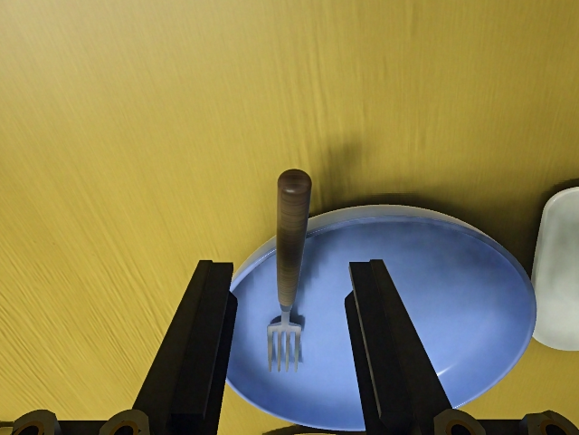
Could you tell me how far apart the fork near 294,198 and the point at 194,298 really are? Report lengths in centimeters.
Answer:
approx. 5.2 cm
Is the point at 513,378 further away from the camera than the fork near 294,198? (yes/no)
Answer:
yes
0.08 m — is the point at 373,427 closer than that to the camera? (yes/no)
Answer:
no
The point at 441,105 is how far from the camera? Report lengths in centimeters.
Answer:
approx. 18.2 cm
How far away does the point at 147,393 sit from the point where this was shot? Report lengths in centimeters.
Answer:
approx. 8.5 cm
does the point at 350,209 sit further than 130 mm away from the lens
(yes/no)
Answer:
yes
